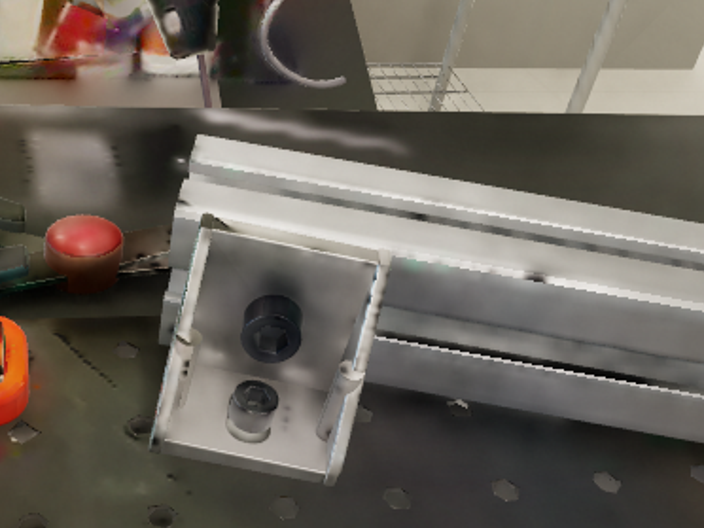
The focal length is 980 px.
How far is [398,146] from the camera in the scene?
0.365 meters

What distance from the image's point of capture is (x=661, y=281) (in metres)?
0.222

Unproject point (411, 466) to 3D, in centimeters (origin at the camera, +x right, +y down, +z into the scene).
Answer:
(1.3, 4.5, 21.7)

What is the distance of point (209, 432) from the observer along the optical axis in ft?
0.673

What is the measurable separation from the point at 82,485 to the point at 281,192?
0.276 feet

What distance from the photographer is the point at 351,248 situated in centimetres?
20.6

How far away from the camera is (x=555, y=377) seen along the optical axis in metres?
0.228

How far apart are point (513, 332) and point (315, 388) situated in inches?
1.92

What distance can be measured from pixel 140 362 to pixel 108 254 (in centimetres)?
4.0

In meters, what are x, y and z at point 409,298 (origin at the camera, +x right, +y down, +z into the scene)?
(0.012, 0.008, 0.216)

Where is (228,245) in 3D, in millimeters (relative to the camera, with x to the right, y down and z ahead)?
(-26, -4, 202)

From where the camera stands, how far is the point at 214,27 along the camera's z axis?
451mm

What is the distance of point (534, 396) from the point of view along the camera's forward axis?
0.759ft

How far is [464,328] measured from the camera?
234mm

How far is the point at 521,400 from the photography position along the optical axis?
0.761ft
